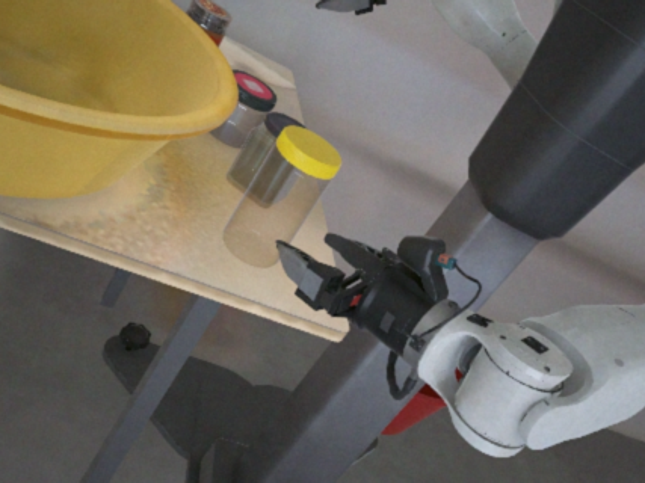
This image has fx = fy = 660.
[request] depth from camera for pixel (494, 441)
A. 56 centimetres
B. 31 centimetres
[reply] A
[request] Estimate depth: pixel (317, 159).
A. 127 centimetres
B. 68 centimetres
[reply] B
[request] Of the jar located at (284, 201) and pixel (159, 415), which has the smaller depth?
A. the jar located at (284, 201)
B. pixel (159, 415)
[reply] A
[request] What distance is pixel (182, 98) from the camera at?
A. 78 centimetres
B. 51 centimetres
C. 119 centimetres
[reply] A
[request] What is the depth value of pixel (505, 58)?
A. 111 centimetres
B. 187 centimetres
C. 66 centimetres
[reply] A
